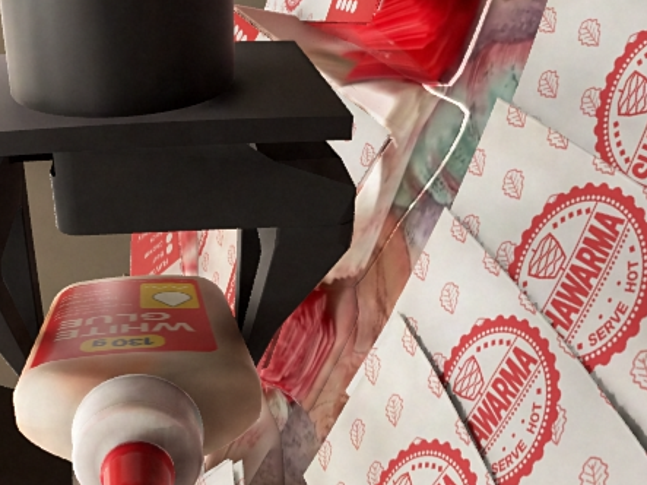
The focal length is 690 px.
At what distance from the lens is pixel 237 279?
0.22 m

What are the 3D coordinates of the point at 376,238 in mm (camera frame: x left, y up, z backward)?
(-31, 2, -399)

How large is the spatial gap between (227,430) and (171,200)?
5.7cm

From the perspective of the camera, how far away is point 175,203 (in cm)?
15.3

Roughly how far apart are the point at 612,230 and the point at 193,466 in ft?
0.61

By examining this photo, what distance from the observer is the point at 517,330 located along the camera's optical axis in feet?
0.91

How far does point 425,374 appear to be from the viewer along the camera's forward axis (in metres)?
0.32

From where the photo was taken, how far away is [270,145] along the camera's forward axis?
0.19 metres

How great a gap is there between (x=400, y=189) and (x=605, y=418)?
195 millimetres

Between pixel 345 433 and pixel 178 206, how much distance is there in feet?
0.78

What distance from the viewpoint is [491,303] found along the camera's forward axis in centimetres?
29.5

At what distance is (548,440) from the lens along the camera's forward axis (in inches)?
9.63

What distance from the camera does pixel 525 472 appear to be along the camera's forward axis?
249 mm

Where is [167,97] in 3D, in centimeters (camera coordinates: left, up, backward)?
(3.3, 3.2, -14.3)

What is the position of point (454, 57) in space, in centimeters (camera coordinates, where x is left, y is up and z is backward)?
(-7.7, 10.3, -37.8)

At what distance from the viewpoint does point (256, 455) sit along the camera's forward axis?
433 millimetres
